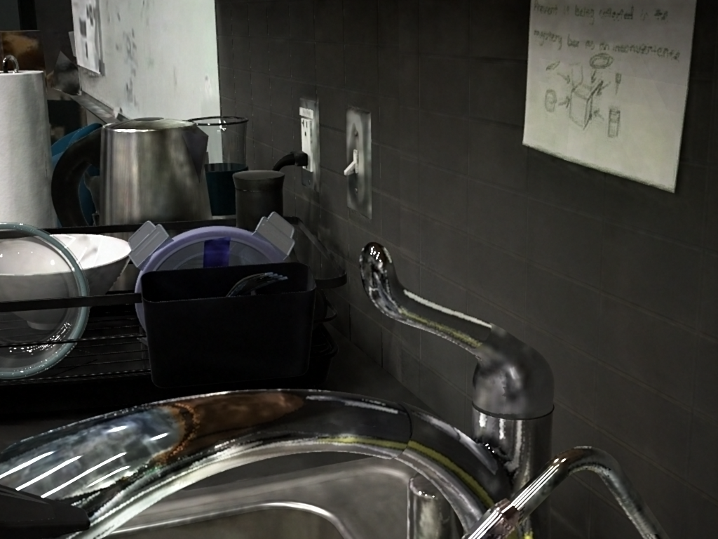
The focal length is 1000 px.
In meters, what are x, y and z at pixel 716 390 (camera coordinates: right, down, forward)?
(0.205, 0.069, 0.573)

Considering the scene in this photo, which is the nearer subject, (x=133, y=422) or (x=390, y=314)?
(x=133, y=422)

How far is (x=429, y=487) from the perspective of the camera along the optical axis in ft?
2.151

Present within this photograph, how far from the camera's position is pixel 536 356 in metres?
0.541

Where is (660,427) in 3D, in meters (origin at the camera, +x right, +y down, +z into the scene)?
(0.189, 0.099, 0.625)

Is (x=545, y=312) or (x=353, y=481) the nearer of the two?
(x=545, y=312)

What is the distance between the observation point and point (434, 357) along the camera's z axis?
3.080 feet

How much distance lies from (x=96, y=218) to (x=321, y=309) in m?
0.628

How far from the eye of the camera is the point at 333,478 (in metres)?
0.815

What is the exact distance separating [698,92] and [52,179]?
94.7 cm

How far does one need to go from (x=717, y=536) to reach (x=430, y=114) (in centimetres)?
44.9

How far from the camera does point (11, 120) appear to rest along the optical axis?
1393 mm

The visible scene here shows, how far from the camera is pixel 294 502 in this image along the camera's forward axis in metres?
0.778

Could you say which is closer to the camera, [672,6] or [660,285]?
[672,6]

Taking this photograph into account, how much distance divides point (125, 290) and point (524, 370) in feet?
2.503

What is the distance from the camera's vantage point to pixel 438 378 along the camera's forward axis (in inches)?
36.81

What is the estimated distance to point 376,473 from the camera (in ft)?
2.699
